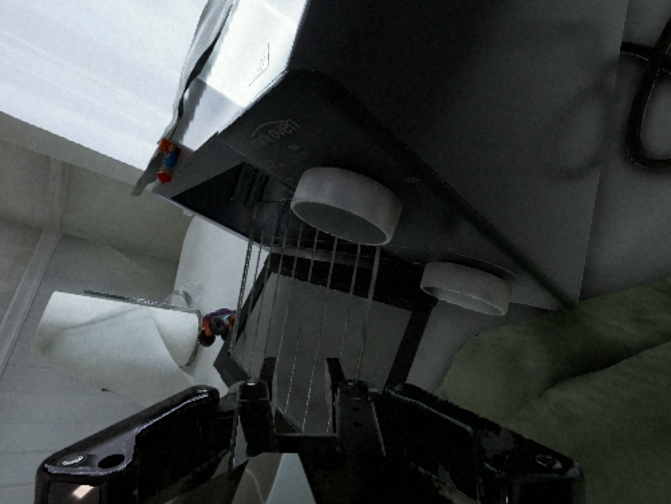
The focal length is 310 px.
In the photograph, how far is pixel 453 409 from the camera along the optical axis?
0.114 metres

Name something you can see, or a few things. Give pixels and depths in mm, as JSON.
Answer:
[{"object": "power cord", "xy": [643, 91], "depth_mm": 197}, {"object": "white paper towel roll", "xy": [107, 329], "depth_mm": 522}]

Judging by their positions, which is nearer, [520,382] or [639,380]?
[639,380]

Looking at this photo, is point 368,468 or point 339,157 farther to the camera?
point 339,157

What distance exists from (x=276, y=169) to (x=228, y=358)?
32.5 cm

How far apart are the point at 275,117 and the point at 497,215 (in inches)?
3.57

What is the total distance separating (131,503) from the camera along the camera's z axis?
0.236 feet

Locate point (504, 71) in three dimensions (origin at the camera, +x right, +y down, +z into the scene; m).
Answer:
(0.060, -0.069, 0.126)

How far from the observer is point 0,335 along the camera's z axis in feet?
3.045

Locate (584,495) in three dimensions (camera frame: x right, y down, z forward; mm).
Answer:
(55, 56, 86)

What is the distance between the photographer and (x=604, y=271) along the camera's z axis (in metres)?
0.195

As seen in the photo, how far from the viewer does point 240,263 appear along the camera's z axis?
0.597 metres

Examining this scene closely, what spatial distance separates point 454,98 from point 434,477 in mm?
110

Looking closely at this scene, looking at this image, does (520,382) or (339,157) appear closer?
(339,157)

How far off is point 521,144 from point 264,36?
0.110 metres

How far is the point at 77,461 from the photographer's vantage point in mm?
71

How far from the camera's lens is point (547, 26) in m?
0.144

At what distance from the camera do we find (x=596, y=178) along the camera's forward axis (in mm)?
187
